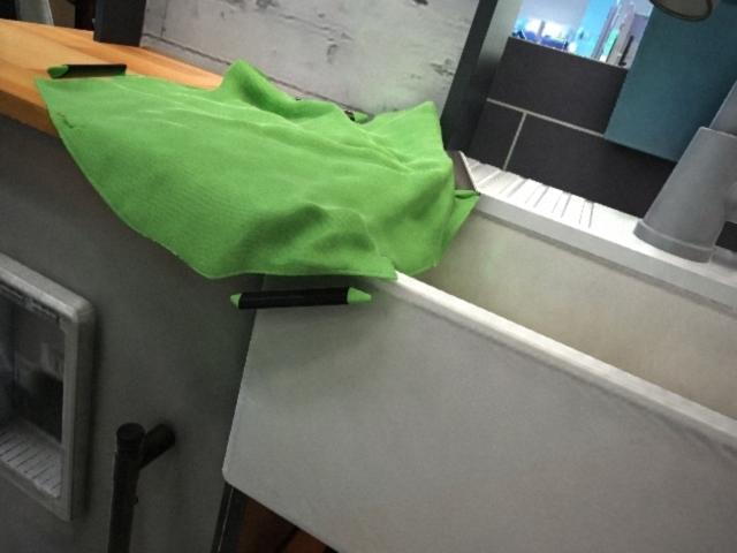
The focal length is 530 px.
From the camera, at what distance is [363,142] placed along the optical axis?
0.313m

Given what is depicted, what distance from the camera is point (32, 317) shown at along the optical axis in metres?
0.359

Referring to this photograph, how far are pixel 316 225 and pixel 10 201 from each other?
0.684 feet

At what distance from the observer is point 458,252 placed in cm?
36.2

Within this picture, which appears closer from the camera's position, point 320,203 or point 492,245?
point 320,203

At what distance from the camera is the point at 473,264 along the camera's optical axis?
360mm

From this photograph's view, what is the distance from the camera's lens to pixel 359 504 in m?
0.245

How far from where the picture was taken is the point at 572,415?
19.2cm

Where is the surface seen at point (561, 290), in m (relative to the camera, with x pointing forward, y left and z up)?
(0.341, -0.125, -0.009)

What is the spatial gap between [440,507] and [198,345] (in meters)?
0.143

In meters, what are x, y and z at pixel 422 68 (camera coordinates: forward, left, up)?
(0.419, -0.043, 0.166)

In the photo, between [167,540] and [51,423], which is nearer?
[167,540]

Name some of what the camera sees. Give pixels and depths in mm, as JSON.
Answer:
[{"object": "green cloth", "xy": [219, 211], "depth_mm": 216}]

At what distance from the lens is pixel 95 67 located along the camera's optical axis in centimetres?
31.1

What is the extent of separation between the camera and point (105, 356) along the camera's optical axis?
308 mm

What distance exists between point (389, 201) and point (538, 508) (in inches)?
5.96

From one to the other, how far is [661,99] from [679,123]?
0.068 feet

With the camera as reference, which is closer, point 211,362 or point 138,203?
point 138,203
